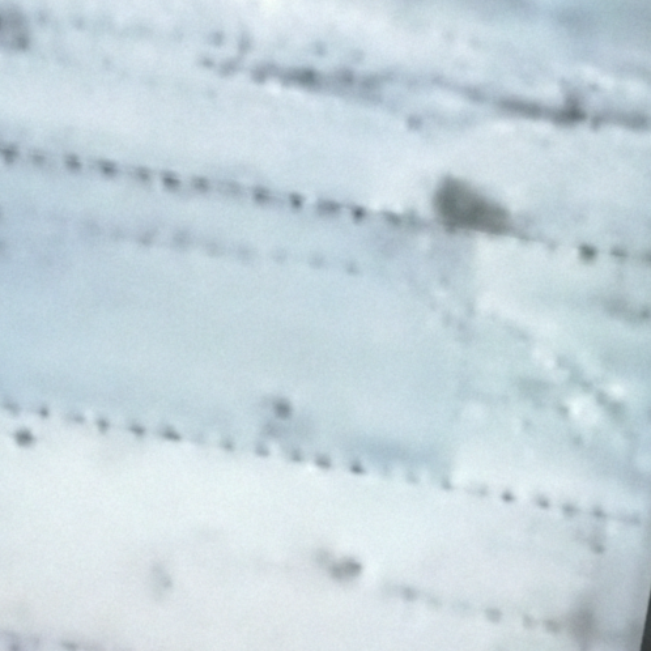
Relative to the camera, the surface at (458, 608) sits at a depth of 1.57 m.
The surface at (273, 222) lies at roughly 1.53 m from the camera.
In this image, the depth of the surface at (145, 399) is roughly 1.56 m.
